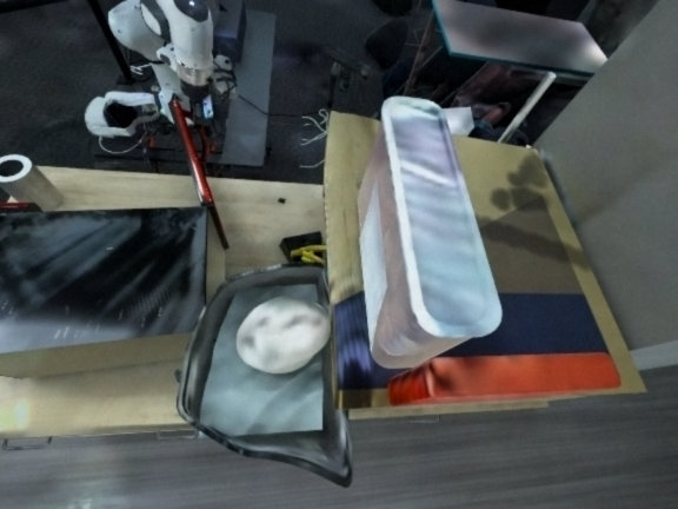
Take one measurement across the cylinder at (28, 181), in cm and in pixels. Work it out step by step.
Actual size ≈ 10.7 cm
Endpoints: (13, 197), (39, 171)
Size in pixels = √((39 - 13)² + (197 - 171)²) = 37 px
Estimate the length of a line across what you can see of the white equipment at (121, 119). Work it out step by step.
Actual size ≈ 15.6 cm
Endpoints: (121, 137), (123, 91)
Size in pixels = √((123 - 121)² + (137 - 91)²) = 46 px
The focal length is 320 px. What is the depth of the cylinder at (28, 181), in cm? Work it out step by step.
Depth = focal length · actual size / size in pixels = 320 · 10.7 / 37 = 92.5 cm
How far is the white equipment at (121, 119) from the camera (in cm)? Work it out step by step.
Depth = focal length · actual size / size in pixels = 320 · 15.6 / 46 = 108.5 cm
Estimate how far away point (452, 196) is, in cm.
51.3
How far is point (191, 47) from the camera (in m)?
0.740
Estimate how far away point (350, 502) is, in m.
1.514
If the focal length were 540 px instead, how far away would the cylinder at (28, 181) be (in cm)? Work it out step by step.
Depth = focal length · actual size / size in pixels = 540 · 10.7 / 37 = 156.2 cm
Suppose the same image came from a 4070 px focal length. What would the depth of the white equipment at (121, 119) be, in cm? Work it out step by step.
Depth = focal length · actual size / size in pixels = 4070 · 15.6 / 46 = 1380.3 cm
